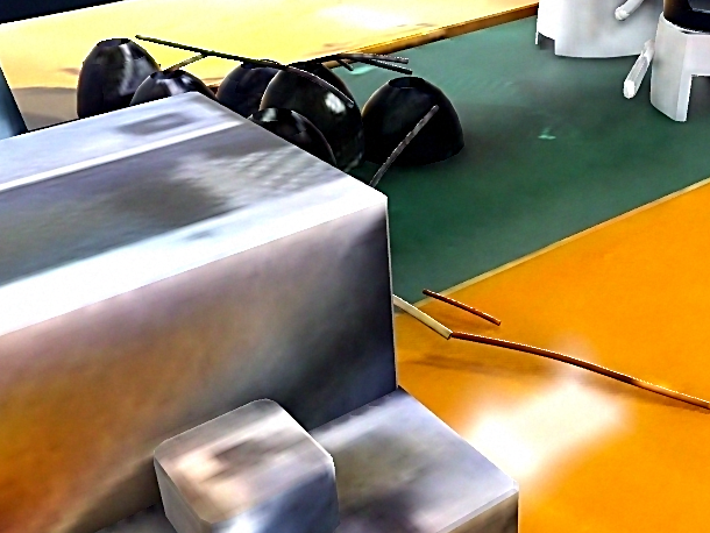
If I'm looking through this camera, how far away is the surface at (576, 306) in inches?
about 17.6 inches
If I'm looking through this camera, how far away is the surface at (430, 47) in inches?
about 36.0 inches
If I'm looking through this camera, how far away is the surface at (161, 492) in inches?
about 9.3 inches
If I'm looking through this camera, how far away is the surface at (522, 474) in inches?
about 13.7 inches
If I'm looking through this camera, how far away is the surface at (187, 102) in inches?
about 13.1 inches
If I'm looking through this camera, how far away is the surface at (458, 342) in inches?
about 16.9 inches
